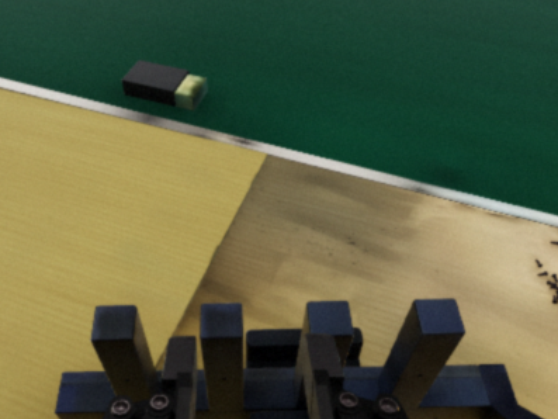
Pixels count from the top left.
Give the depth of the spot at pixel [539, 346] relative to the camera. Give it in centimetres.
The depth is 36.7 cm.
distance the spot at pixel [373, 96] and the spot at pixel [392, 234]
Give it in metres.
It's about 0.166 m.
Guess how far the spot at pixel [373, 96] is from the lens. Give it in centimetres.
Depth: 53.3 cm.
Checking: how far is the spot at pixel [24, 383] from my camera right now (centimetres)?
It's roughly 32.6 cm from the lens.
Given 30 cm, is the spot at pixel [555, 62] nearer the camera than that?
no
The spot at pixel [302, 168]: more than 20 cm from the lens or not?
yes
